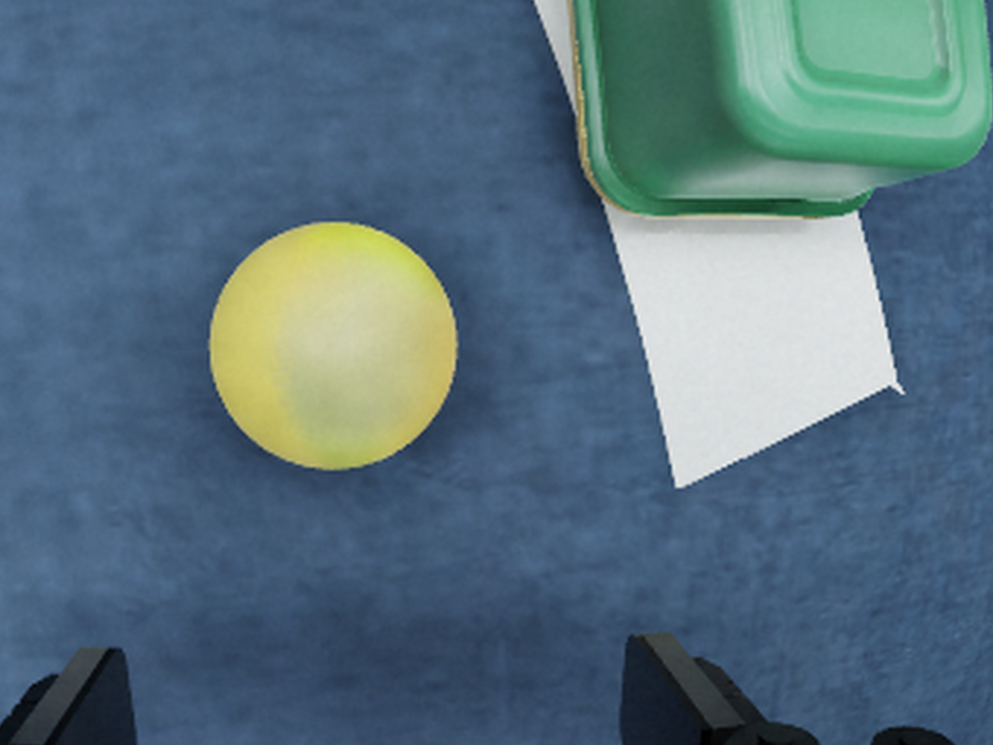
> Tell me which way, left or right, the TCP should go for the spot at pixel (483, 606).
right
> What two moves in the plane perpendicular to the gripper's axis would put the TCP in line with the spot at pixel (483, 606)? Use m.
right by 0.027; down by 0.010
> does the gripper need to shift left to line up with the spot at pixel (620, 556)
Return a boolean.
false
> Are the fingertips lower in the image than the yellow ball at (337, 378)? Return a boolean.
true
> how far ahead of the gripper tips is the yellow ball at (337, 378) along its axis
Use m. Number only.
0.013
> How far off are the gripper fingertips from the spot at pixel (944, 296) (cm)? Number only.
18.0
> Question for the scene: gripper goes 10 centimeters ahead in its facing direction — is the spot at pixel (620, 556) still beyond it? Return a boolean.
false
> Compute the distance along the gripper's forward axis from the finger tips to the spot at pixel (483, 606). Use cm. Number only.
6.4
